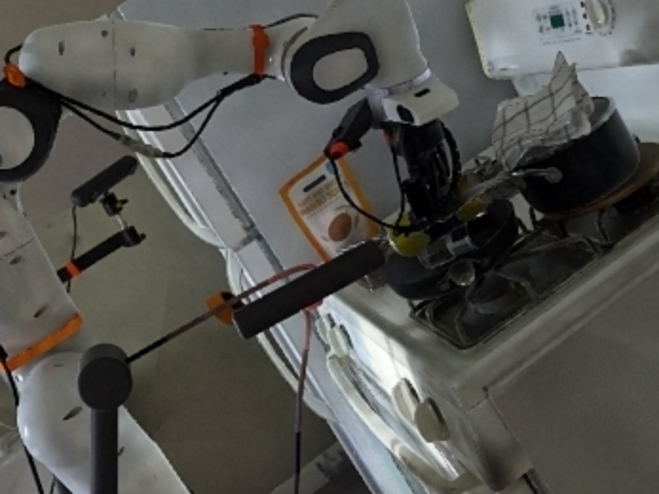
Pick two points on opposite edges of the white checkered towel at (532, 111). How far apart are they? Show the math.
True size ≈ 13.7 cm
Opposite edges: (491, 132), (584, 87)
Apparent size = √((584 - 491)² + (132 - 87)²) = 103 px
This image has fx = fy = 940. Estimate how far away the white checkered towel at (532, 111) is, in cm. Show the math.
Depth = focal length · true size / apparent size = 940 · 13.7 / 103 = 125.0 cm
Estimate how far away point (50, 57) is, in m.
1.091
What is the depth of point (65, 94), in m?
1.097
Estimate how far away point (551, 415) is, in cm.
108.2
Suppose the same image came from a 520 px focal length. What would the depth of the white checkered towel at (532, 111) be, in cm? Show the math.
Depth = focal length · true size / apparent size = 520 · 13.7 / 103 = 69.2 cm
